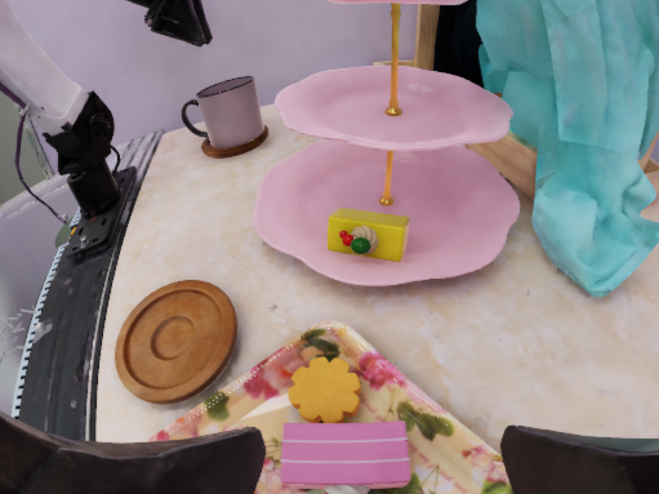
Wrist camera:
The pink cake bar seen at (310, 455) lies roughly seven centimetres from the fingertips.
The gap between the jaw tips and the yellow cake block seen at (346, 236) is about seventeen centimetres.
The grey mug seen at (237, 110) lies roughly forty-four centimetres from the fingertips.
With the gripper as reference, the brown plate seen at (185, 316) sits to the left.
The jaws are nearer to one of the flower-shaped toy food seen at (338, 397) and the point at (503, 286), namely the flower-shaped toy food seen at (338, 397).
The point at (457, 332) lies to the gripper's right.
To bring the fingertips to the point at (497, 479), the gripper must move six centimetres right, eight centimetres down and two centimetres forward.
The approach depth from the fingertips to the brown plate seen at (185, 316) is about twelve centimetres.
